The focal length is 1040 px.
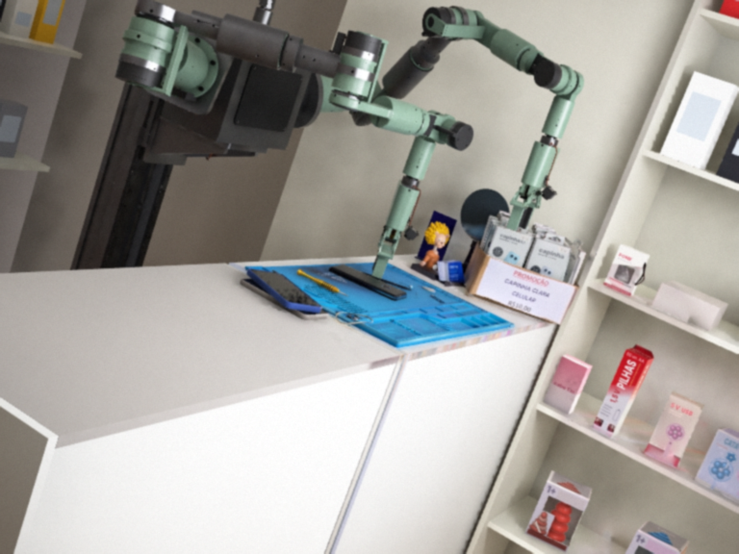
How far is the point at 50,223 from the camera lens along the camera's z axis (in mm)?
3799

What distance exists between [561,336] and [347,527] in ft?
2.830

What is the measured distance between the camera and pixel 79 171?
12.215 feet

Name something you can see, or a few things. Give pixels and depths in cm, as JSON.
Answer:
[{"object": "dark phone", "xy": [258, 289], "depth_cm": 184.4}, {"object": "toy box", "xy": [565, 504], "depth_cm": 265.4}, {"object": "phone case pack", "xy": [514, 243], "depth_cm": 240.4}, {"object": "plain white box", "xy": [706, 318], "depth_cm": 243.4}, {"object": "brown cardboard box", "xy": [546, 302], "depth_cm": 243.3}]

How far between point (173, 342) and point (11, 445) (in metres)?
0.391

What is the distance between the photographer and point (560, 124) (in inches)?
87.43

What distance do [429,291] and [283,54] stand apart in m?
0.679

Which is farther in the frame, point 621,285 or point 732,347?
point 621,285

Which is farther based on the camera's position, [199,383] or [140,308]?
[140,308]

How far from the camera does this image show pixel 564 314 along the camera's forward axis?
2445 millimetres

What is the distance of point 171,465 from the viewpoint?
1312 millimetres

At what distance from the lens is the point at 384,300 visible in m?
2.115

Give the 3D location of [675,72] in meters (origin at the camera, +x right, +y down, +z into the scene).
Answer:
(0.709, -0.475, 2.423)

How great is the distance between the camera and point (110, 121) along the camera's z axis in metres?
3.647

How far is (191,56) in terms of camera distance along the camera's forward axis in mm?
2024

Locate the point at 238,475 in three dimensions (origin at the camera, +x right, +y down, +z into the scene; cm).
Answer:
(-18.6, 28.1, 147.6)

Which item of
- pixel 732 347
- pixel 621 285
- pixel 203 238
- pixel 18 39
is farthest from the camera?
pixel 203 238

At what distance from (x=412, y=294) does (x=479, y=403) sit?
0.291 metres
